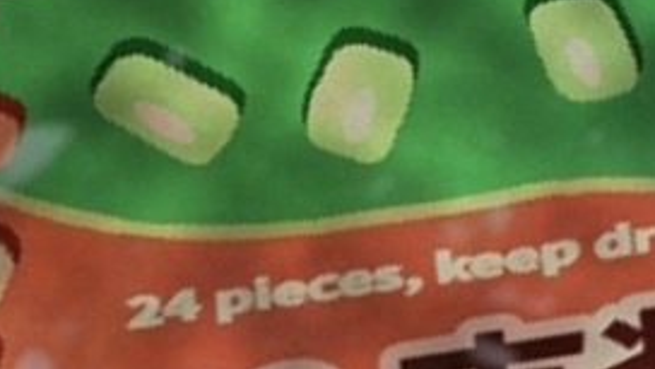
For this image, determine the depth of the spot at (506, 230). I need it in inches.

7.7 in

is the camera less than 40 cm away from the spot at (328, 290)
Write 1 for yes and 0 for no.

1

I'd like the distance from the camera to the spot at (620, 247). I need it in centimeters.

19.4 cm

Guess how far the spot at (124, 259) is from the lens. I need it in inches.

7.5 in

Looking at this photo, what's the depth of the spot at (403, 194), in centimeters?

19.3 cm

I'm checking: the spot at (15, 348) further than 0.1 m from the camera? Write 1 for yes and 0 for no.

1

